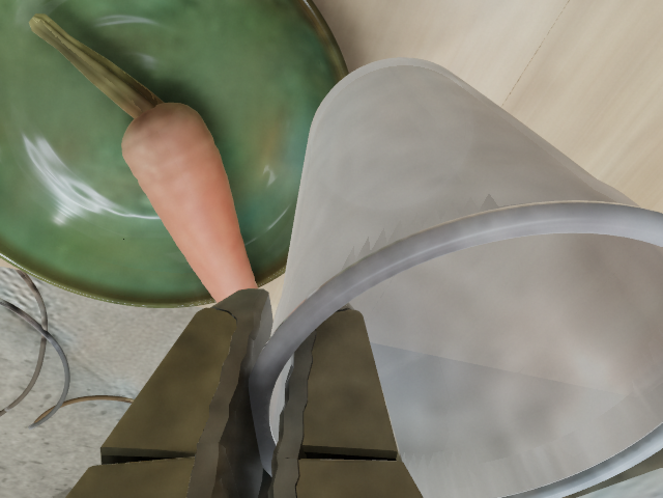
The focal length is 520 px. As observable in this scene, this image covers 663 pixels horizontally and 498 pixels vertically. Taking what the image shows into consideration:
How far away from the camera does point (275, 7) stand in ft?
0.71

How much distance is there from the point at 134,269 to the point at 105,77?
0.374 feet

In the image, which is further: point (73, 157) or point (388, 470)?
point (73, 157)

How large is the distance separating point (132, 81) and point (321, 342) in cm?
17.9

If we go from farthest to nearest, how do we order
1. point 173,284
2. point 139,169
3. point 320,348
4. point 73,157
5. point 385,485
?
point 173,284, point 73,157, point 139,169, point 320,348, point 385,485

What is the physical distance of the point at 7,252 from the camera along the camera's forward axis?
263 mm

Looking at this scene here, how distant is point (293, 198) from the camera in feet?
0.92

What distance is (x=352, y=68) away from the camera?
10.26 inches

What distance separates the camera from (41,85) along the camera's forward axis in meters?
0.24

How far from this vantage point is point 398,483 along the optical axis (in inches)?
3.05

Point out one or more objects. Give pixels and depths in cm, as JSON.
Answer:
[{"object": "orange tapered cylinder", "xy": [200, 216], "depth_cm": 24.1}]

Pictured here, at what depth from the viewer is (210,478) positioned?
7.5 centimetres

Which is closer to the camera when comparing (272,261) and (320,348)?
(320,348)

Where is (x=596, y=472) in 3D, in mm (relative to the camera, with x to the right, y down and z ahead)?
(68, 57, 133)

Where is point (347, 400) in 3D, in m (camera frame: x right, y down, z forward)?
(0.003, 0.027, 0.091)

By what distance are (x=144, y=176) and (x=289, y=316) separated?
0.17m

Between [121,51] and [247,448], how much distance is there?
203 mm

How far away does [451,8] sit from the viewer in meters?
0.25
